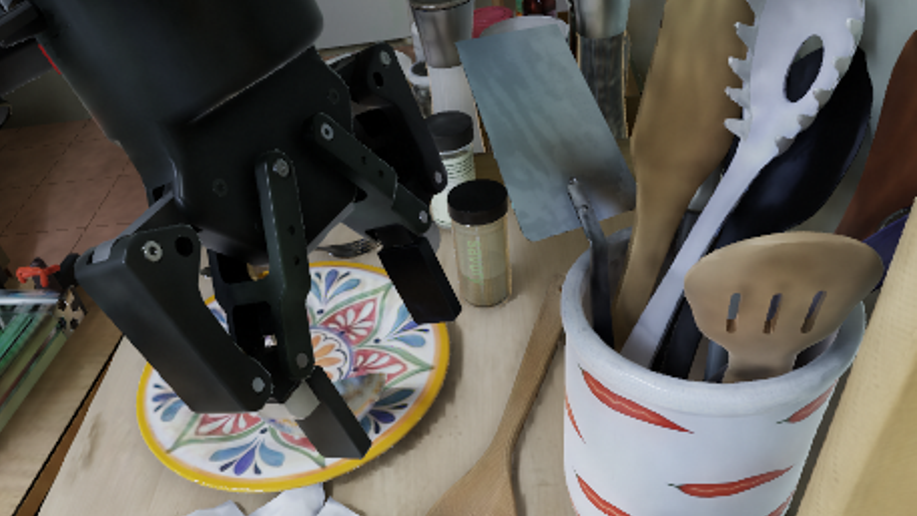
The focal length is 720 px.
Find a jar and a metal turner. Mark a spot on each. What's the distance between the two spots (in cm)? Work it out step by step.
Jar: pixel (488, 284), depth ≈ 62.2 cm
Metal turner: pixel (580, 151), depth ≈ 39.4 cm
Offset in the image plane ≈ 5.6 cm
Depth offset = 62.2 - 39.4 = 22.8 cm
Straight-line distance = √(offset in the image plane² + depth offset²) = √(5.6² + 22.8²) = 23.5 cm
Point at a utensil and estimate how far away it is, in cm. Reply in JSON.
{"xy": [815, 9], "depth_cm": 33.6}
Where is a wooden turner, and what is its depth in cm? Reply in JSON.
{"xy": [705, 35], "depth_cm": 35.1}
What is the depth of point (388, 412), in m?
0.553
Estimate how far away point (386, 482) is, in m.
0.526
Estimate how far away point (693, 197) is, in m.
0.400
